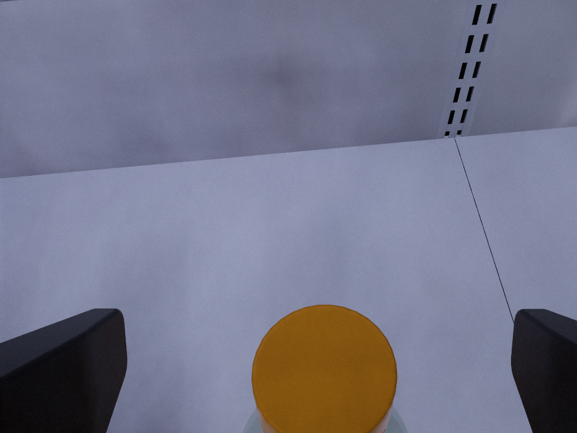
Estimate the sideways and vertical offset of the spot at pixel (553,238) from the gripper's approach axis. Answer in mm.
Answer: 181 to the right and 94 down
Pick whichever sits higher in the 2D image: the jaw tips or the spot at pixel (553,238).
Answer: the spot at pixel (553,238)
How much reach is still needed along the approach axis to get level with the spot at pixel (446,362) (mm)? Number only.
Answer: 274
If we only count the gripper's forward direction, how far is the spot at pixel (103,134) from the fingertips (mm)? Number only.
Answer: 377
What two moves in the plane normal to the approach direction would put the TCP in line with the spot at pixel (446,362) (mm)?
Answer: 87 to the right and 158 down
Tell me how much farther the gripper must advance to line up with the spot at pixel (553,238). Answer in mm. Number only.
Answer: 346
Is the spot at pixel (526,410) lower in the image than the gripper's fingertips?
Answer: yes
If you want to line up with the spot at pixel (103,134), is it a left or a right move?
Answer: left
